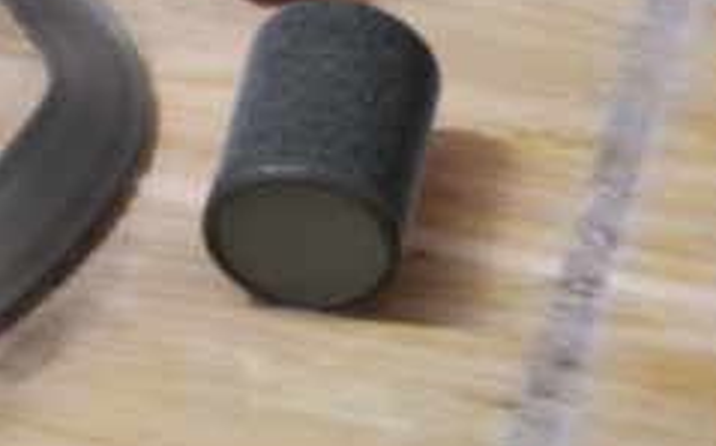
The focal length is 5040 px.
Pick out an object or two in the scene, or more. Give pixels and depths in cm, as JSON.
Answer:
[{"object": "black cylinder", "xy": [325, 202], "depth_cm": 192.5}]

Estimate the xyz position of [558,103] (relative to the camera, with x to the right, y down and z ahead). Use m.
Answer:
(0.082, -0.049, 2.052)

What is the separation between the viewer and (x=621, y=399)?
1941 mm

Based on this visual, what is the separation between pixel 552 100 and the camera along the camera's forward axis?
2054mm

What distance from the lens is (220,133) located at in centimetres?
204.1

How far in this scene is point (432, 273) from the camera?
198.7 centimetres

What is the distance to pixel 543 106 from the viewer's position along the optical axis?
205.1 centimetres

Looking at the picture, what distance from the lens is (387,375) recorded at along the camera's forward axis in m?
1.950

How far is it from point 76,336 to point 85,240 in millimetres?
51

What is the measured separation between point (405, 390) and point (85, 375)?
0.407 feet

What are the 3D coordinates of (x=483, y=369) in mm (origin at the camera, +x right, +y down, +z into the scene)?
(49, 57, 1952)

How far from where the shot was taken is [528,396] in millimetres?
1942

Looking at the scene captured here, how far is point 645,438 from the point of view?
1928mm
